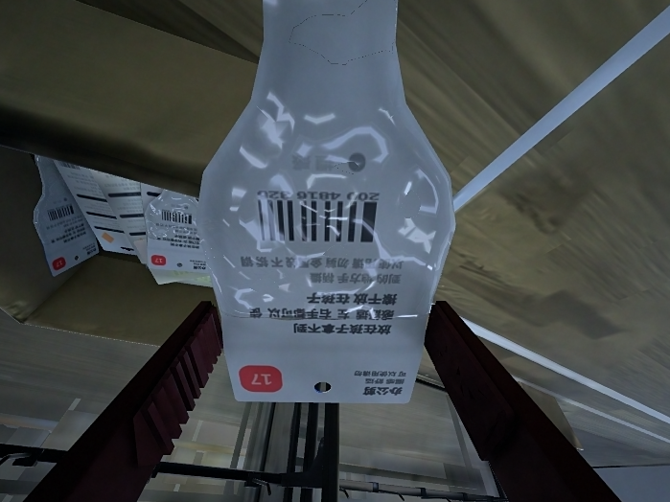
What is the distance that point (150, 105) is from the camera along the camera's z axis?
188mm

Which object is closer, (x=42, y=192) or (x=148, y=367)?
(x=148, y=367)

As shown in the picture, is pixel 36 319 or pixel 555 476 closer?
pixel 555 476

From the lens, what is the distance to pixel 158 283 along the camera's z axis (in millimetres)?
397

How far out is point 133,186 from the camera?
322 mm

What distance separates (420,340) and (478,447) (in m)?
0.037

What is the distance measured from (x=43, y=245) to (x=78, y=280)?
75 millimetres

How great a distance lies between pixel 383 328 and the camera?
9.5 cm

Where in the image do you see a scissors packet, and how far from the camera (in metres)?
(66, 240), 0.353 metres

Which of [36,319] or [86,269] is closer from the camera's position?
[36,319]

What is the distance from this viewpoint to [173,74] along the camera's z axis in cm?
20.5

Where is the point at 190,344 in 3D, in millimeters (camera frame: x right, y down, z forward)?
(-46, 30, 73)

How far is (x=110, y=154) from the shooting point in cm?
16.5

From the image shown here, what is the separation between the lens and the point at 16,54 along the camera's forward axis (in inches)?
6.81

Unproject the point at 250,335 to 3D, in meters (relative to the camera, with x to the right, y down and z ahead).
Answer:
(-0.035, 0.035, 0.094)

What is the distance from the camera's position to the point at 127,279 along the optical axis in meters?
0.396

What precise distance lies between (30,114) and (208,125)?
115 mm

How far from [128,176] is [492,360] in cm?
23.2
